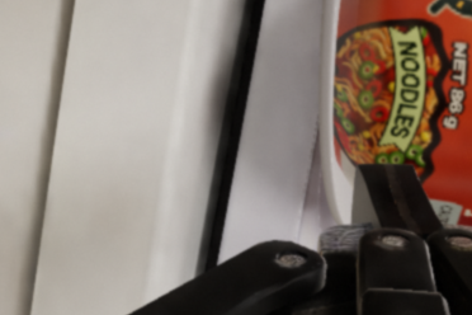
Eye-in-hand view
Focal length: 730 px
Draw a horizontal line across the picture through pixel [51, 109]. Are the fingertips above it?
no
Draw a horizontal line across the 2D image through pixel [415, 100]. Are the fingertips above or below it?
below
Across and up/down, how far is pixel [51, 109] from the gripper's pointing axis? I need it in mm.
111 millimetres left, 18 millimetres down
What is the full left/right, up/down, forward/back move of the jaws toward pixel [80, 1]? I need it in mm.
96 millimetres left, 24 millimetres up, 131 millimetres forward
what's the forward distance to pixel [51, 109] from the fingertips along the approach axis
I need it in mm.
127 millimetres
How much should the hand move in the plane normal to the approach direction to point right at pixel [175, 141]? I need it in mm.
59 millimetres left, 23 millimetres down
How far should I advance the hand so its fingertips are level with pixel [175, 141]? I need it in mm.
104 millimetres
